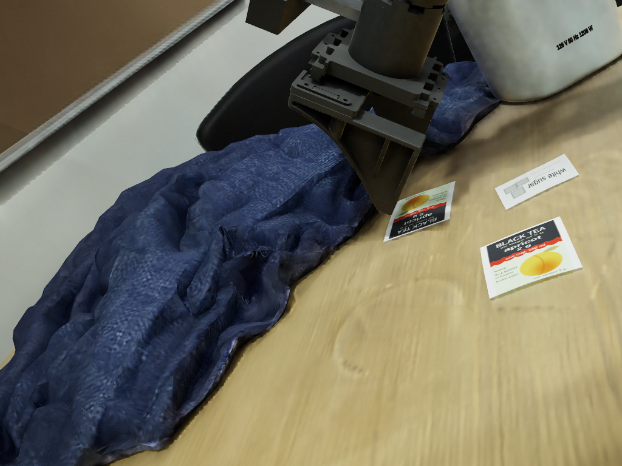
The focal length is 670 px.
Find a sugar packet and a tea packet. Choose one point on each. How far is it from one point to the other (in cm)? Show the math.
Sugar packet: at (551, 172), depth ≈ 50.1 cm
Tea packet: at (437, 200), depth ≈ 56.4 cm
Offset in the image plane ≈ 7.5 cm
Depth offset = 56.4 − 50.1 = 6.3 cm
Straight-line distance = √(offset in the image plane² + depth offset²) = √(7.5² + 6.3²) = 9.8 cm
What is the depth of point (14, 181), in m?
0.96
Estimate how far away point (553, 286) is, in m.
0.40
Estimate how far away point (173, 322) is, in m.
0.51
